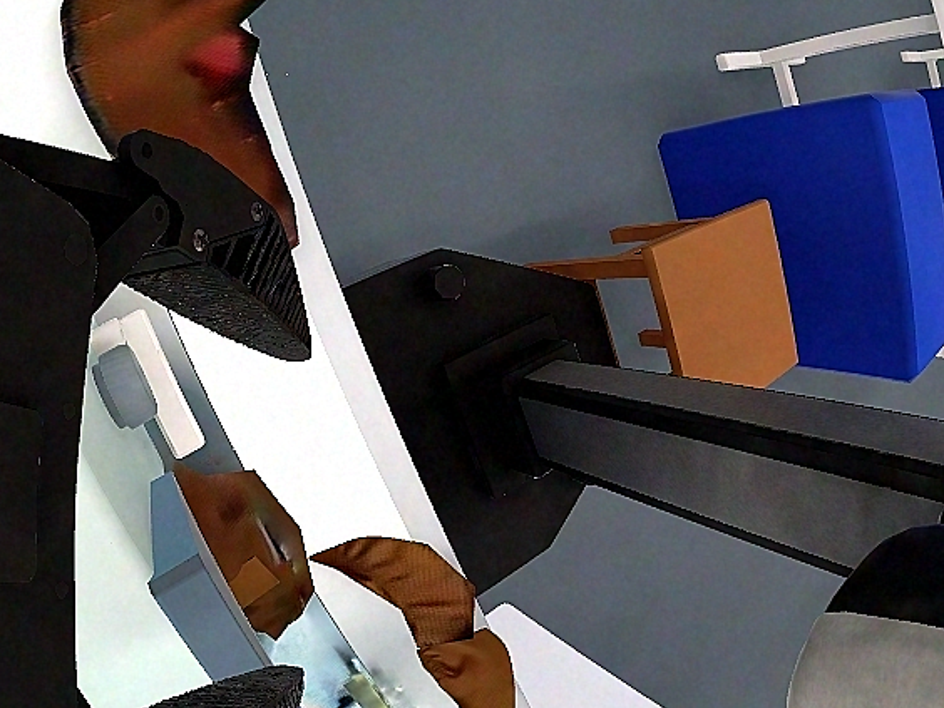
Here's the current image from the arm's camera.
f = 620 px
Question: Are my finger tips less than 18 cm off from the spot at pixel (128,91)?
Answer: No

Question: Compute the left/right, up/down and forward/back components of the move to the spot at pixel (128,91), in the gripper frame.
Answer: 18.3 cm left, then 24.2 cm up, then 2.6 cm forward

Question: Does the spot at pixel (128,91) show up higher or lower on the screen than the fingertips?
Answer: Higher

